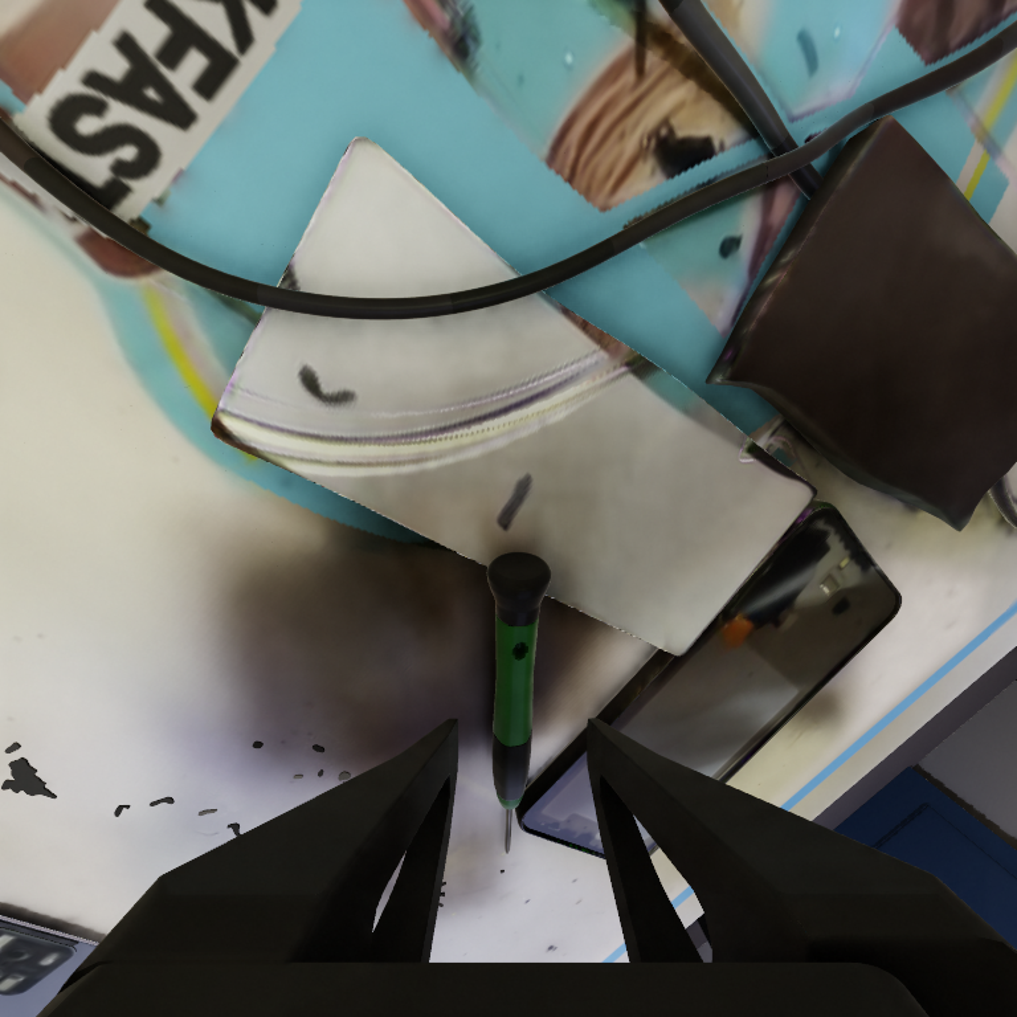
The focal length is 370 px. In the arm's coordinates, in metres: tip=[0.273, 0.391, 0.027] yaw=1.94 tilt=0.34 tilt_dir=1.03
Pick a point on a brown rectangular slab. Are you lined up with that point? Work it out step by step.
Brown rectangular slab: at (881, 352)
Where the gripper would land: (516, 717)
Gap right in the image: about 0.108 m
Gap up in the image: about 0.106 m
Image right, in the arm's axes = (cos(yaw), sin(yaw)) = (cos(1.94), sin(1.94)) = (-0.361, 0.933)
Image up, in the arm's axes = (-sin(yaw), cos(yaw)) = (-0.933, -0.361)
Move = gap right * image right + gap up * image up = 0.108 * (-0.361, 0.933) + 0.106 * (-0.933, -0.361) = (-0.138, 0.062) m
Goal = tip + move = (0.273, 0.391) + (-0.138, 0.062) = (0.135, 0.453) m
Distance to move = sqrt((-0.138)^2 + 0.062^2) = 0.151 m
Lined up (within 0.02 m)? 0.151 >= 0.02, so no
